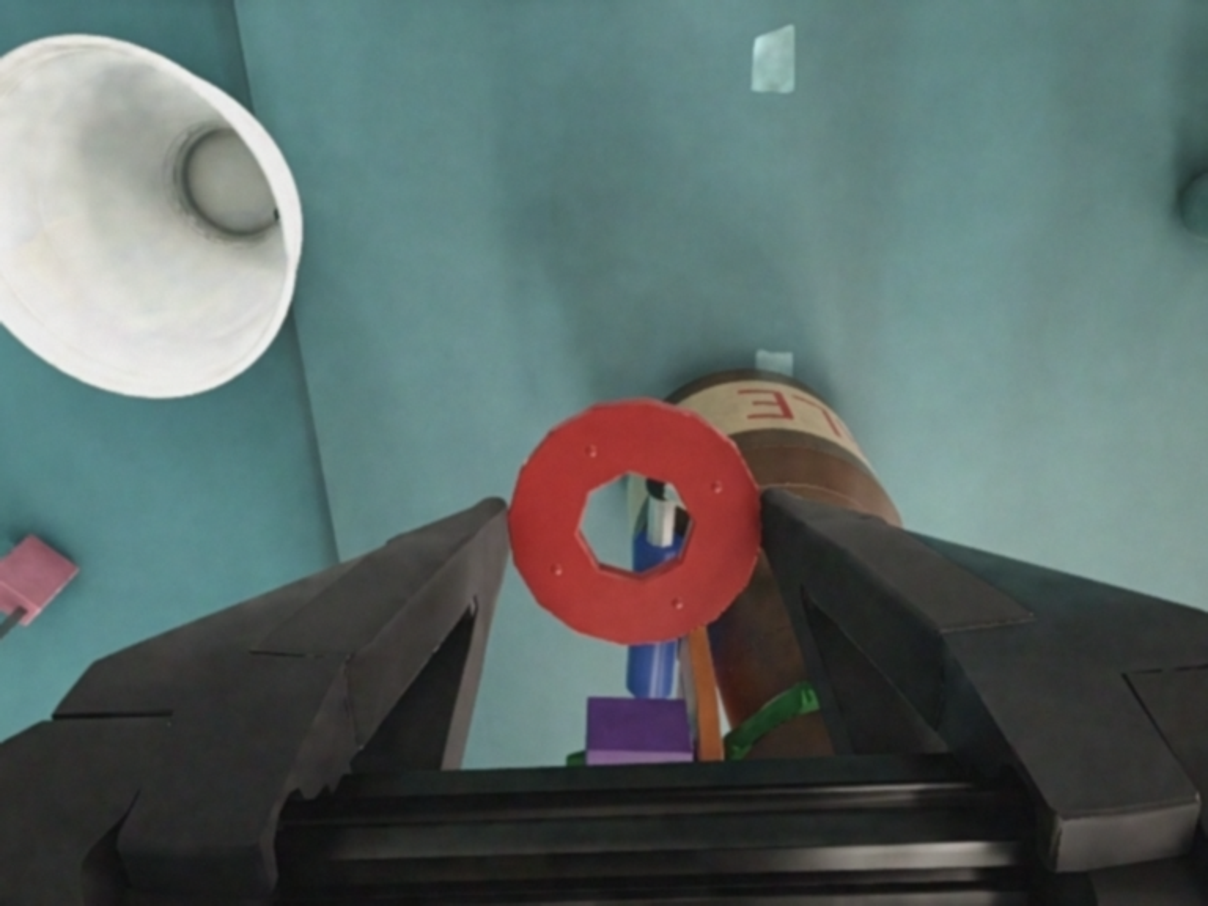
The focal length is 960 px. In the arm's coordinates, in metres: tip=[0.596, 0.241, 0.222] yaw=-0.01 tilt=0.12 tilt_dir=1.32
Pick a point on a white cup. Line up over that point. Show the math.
White cup: pixel (90, 136)
Where the gripper would land: (617, 287)
Offset right in the picture ≈ -0.135 m
Offset up in the picture ≈ 0.058 m
Picture right, in the arm's axes = (cos(yaw), sin(yaw)) = (cos(-0.01), sin(-0.01)) = (1.000, -0.010)
Picture up, in the arm's axes = (-sin(yaw), cos(yaw)) = (0.010, 1.000)
Move = offset right × picture right + offset up × picture up = -0.135 × (1.000, -0.010) + 0.058 × (0.010, 1.000) = (-0.134, 0.059) m
Goal = tip + move = (0.596, 0.241) + (-0.134, 0.059) = (0.462, 0.300) m
Distance to move = √((-0.134)² + 0.059²) = 0.146 m
Lined up already (within 0.02 m)? 0.146 ≥ 0.02, so no
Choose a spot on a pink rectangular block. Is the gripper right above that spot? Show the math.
Pink rectangular block: pixel (24, 596)
Where the gripper would land: (617, 287)
Offset right in the picture ≈ -0.200 m
Offset up in the picture ≈ -0.084 m
Picture right, in the arm's axes = (cos(yaw), sin(yaw)) = (cos(-0.01), sin(-0.01)) = (1.000, -0.010)
Picture up, in the arm's axes = (-sin(yaw), cos(yaw)) = (0.010, 1.000)
Move = offset right × picture right + offset up × picture up = -0.200 × (1.000, -0.010) + (-0.084) × (0.010, 1.000) = (-0.201, -0.082) m
Goal = tip + move = (0.596, 0.241) + (-0.201, -0.082) = (0.395, 0.159) m
Distance to move = √((-0.201)² + (-0.082)²) = 0.217 m
Lined up (within 0.02 m)? 0.217 ≥ 0.02, so no
